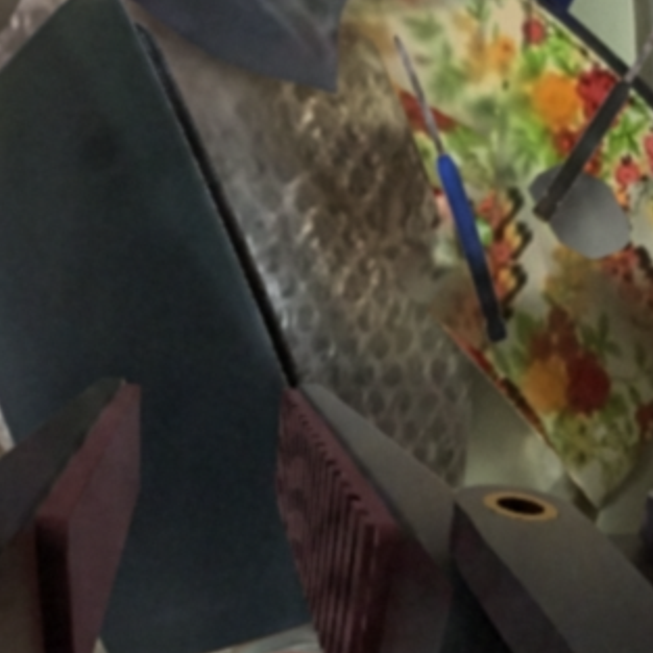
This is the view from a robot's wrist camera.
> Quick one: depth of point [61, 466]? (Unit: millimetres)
about 64 mm
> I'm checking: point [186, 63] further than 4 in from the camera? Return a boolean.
true
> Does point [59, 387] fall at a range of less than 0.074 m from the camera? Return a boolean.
false
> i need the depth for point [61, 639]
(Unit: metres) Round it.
about 0.05 m
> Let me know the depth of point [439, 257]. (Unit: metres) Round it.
about 0.17 m
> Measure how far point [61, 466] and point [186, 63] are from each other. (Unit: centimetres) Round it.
about 12 cm
